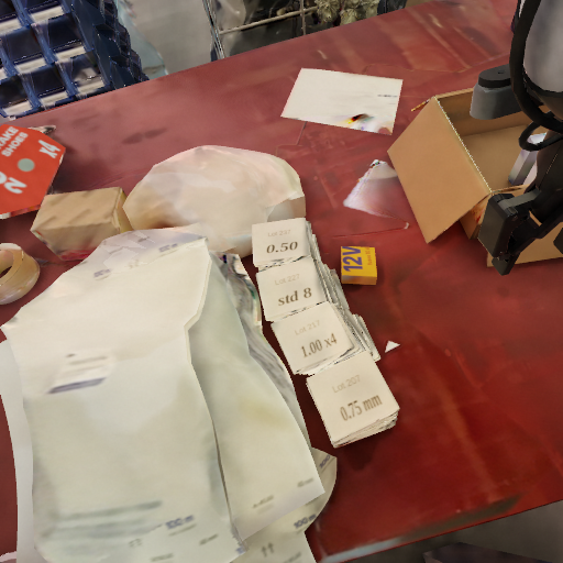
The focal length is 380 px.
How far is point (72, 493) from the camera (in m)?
0.399
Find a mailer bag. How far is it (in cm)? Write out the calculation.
Location: (116, 432)
Opposite edges: (26, 416), (203, 393)
Size in pixels = √((203 − 26)² + (416 − 393)²) = 178 px
Actual size ≈ 20.4 cm
Depth = focal length × actual size / size in pixels = 380 × 20.4 / 178 = 43.6 cm
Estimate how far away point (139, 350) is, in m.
0.421
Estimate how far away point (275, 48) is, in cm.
110.2
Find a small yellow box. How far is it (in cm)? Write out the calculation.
Location: (362, 268)
Opposite edges: (359, 247), (359, 283)
Size in pixels = 283 − 247 = 36 px
Actual size ≈ 6.4 cm
Depth = focal length × actual size / size in pixels = 380 × 6.4 / 36 = 67.6 cm
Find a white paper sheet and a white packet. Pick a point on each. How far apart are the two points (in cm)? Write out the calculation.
White paper sheet: at (373, 108), depth ≈ 90.3 cm
White packet: at (282, 245), depth ≈ 59.5 cm
Difference in the image plane ≈ 41.8 cm
Depth difference = 90.3 − 59.5 = 30.8 cm
Straight-line distance = √(difference in the image plane² + depth difference²) = √(41.8² + 30.8²) = 51.9 cm
